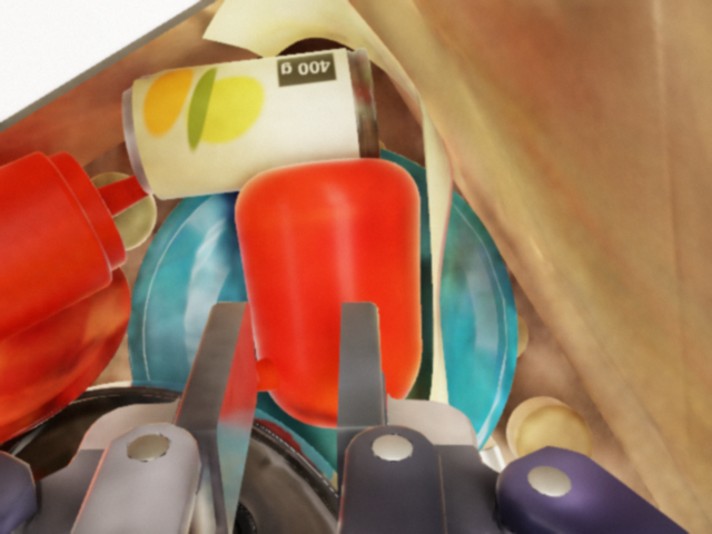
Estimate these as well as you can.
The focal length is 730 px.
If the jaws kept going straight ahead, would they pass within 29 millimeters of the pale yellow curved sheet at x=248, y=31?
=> No.
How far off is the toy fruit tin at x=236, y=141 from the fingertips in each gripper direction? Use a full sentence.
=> Your fingertips get to the toy fruit tin at x=236, y=141 if you move the hand 16 millimeters left, 28 millimeters up and 42 millimeters forward.
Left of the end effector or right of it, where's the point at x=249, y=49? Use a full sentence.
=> To reach the point at x=249, y=49, the hand has to go left.
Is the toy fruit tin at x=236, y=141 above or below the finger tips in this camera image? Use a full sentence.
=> In the camera image, the toy fruit tin at x=236, y=141 is above the finger tips.
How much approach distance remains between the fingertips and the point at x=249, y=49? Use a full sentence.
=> The remaining forward travel before the fingers are even with the point at x=249, y=49 is 84 millimeters.
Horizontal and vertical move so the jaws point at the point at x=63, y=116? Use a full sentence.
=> The end effector points straight at the point at x=63, y=116 after shifting 58 millimeters left and 30 millimeters up.
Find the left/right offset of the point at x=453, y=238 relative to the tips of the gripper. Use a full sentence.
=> The arm's lateral step to align the jaws with the point at x=453, y=238 is 35 millimeters right.
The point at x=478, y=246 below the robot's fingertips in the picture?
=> No.
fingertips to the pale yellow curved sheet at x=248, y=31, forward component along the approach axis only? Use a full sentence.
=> Along the tool axis, the pale yellow curved sheet at x=248, y=31 sits beyond the tool tip by 74 millimeters.
